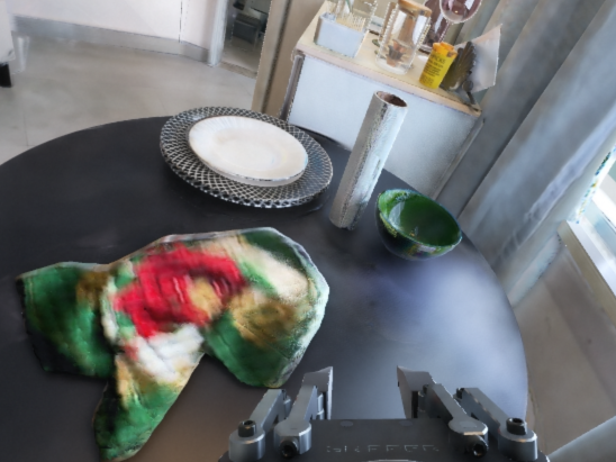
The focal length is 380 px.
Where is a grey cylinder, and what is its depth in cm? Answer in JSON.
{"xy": [381, 142], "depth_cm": 49.5}
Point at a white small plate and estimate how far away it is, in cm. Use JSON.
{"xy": [253, 161], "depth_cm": 61.0}
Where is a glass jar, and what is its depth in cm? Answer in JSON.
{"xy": [398, 41], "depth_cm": 69.9}
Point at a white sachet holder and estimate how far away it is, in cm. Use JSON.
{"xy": [337, 43], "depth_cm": 70.2}
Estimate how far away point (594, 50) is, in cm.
52.0
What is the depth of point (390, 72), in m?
0.735
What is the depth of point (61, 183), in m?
0.472
